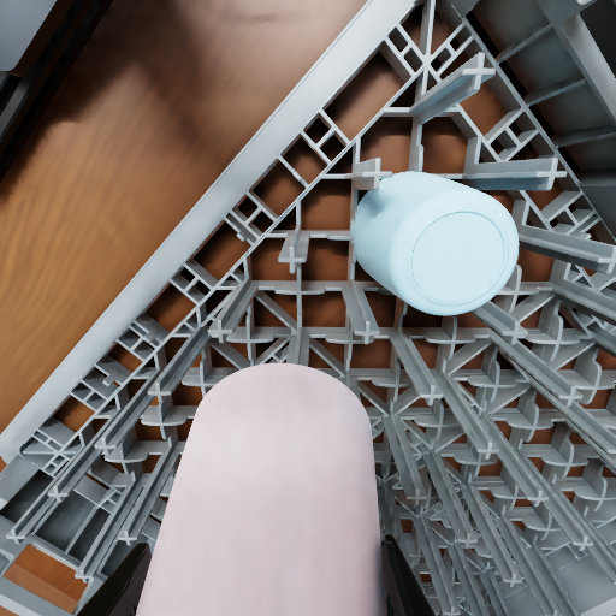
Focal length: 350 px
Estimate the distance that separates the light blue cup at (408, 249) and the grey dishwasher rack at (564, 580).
distance from the light blue cup at (408, 249) to the grey dishwasher rack at (564, 580) is roughly 400 mm

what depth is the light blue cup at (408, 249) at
The light blue cup at (408, 249) has a depth from the camera of 150 mm.

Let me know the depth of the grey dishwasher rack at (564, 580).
The grey dishwasher rack at (564, 580) lies at roughly 335 mm from the camera.

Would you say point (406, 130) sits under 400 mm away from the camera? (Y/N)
Y

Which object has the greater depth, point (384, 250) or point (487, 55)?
For point (384, 250) versus point (487, 55), the deeper object is point (487, 55).

